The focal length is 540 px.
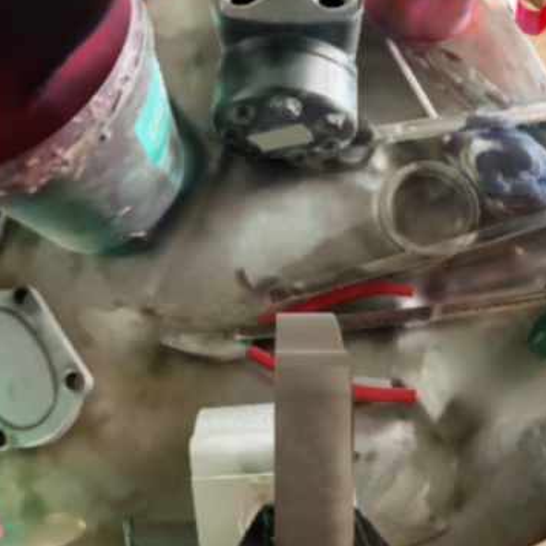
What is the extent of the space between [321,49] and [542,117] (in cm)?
15.6

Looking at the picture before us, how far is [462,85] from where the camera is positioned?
328mm

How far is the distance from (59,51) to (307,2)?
15.3 centimetres

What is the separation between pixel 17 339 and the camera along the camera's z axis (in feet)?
0.978

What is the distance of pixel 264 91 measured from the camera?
25.4 cm

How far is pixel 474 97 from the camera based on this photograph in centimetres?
32.6

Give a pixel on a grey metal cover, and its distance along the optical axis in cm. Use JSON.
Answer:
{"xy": [29, 391], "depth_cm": 29.1}

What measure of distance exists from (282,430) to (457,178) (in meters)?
0.271

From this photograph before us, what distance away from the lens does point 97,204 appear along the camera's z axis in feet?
0.819

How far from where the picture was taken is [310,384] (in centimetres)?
8.1

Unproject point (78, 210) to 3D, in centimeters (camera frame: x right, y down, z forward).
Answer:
(-9.4, -2.8, 24.6)

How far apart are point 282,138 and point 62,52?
0.478 ft

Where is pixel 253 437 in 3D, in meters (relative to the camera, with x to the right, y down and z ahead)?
(-0.008, 0.069, 0.218)

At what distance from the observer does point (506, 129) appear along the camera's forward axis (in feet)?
1.016

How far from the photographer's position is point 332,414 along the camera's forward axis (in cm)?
7.9
